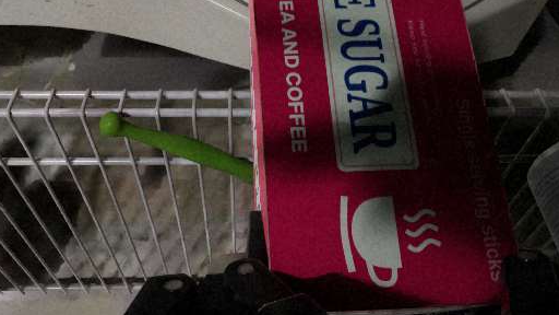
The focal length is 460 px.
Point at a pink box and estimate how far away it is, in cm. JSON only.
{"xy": [380, 108], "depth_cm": 13.3}
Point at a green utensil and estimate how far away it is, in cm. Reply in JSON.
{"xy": [174, 146], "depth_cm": 32.5}
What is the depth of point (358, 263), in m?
0.120
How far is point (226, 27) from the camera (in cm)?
47.0
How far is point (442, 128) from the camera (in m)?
0.132
